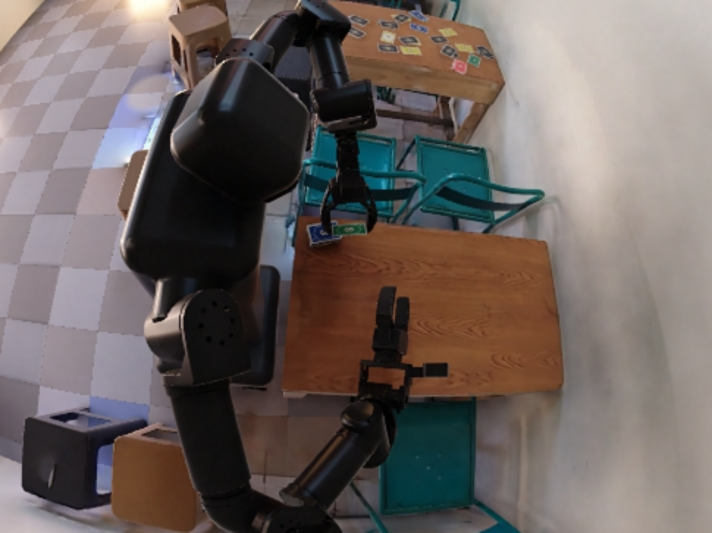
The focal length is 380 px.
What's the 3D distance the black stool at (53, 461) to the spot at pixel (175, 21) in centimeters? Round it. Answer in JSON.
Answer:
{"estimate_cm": 217}
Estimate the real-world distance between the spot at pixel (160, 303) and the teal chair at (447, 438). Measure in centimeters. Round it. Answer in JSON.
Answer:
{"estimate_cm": 105}
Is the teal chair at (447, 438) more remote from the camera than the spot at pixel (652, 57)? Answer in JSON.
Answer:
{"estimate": true}
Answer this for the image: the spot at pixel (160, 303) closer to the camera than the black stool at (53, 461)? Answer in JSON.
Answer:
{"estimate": true}
